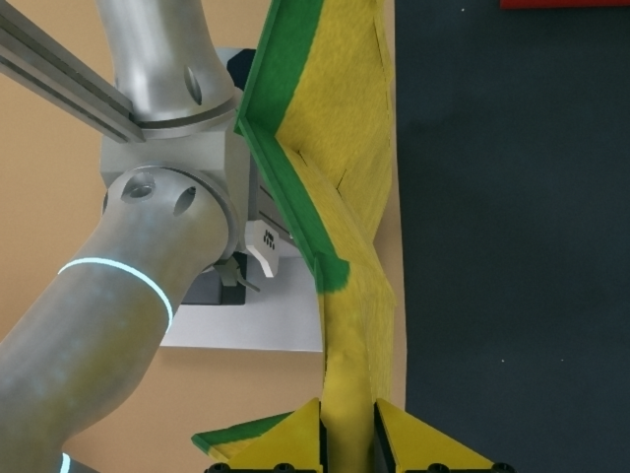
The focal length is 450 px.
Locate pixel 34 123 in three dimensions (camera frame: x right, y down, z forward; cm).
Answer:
(-96.0, -38.6, 154.3)

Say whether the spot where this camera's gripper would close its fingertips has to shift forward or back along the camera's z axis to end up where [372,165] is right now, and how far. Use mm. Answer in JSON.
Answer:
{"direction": "forward", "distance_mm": 240}

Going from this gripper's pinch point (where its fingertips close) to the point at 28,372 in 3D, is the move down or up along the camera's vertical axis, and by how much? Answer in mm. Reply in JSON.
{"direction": "down", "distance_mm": 50}

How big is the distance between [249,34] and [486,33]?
106.2 cm

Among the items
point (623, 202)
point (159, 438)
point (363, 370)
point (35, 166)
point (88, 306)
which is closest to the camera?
point (363, 370)

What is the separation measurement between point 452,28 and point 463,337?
40.7 centimetres

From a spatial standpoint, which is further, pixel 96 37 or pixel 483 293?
pixel 96 37

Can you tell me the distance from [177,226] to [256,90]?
37.0 cm

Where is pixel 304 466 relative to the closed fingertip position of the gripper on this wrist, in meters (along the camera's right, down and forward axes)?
(-0.010, -0.011, -0.034)

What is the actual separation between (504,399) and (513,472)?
515 millimetres

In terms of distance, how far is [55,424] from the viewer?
1.085 feet

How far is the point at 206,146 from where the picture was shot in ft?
1.885

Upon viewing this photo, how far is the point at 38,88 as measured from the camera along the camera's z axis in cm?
43.9

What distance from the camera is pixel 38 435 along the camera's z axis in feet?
1.044

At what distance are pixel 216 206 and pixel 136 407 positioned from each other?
104.7 cm

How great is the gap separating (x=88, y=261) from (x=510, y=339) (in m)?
0.476

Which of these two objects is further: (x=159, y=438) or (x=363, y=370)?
(x=159, y=438)

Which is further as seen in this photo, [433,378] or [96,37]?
[96,37]

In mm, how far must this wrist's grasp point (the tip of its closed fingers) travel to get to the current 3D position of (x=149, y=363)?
372

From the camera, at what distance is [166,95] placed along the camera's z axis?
1.797 ft

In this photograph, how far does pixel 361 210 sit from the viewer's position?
0.385 meters

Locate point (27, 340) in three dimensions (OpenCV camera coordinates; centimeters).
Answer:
(-23.0, 8.3, 36.0)

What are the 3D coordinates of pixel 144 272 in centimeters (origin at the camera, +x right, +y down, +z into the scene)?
(-17.0, 3.6, 44.9)

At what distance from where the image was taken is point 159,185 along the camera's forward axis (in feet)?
1.737

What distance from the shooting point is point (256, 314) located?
48.36 inches

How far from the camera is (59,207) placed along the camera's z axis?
58.41 inches

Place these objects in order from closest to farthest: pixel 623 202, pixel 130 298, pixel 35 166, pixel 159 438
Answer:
pixel 130 298 < pixel 623 202 < pixel 159 438 < pixel 35 166
